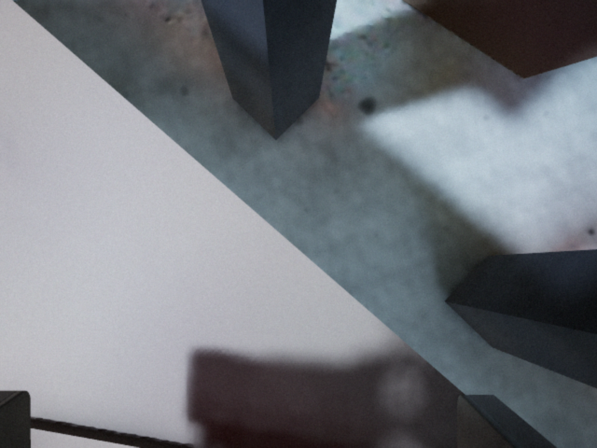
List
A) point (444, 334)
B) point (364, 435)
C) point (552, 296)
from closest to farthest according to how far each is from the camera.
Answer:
1. point (364, 435)
2. point (552, 296)
3. point (444, 334)

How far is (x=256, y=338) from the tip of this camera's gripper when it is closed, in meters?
0.036

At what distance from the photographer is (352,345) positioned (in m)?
0.141

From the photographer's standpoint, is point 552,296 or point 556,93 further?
point 556,93

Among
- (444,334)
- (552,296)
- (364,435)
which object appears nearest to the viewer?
(364,435)

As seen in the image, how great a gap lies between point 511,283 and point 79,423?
0.747 meters

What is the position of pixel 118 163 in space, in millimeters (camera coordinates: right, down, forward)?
(-57, -19, 145)

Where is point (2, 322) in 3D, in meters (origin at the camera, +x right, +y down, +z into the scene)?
(-0.091, 0.030, 0.139)

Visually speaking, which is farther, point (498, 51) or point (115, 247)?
point (498, 51)

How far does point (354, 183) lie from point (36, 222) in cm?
87.9

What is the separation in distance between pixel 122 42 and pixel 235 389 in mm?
1050

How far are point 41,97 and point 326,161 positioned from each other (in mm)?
867

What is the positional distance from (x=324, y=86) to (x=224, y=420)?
948 millimetres

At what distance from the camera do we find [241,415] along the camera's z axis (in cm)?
13.8

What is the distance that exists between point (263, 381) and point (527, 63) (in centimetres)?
108.5

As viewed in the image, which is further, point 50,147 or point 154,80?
point 154,80

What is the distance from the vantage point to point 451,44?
1027mm

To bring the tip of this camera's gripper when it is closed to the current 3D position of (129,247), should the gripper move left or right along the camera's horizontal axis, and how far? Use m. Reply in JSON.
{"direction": "left", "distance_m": 0.041}

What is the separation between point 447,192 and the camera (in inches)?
39.22

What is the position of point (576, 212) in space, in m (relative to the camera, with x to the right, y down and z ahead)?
(0.582, -0.024, 0.998)

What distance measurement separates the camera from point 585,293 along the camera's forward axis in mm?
567

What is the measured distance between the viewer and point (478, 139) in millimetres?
1008

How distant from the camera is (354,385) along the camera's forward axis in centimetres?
14.0

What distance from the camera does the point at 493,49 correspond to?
3.345 feet

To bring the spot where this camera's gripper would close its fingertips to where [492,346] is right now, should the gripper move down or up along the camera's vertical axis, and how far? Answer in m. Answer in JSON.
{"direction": "down", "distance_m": 0.201}

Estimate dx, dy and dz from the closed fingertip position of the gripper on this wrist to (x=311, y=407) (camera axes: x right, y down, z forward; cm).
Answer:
(1.5, 1.1, 3.3)

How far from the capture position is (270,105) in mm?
782
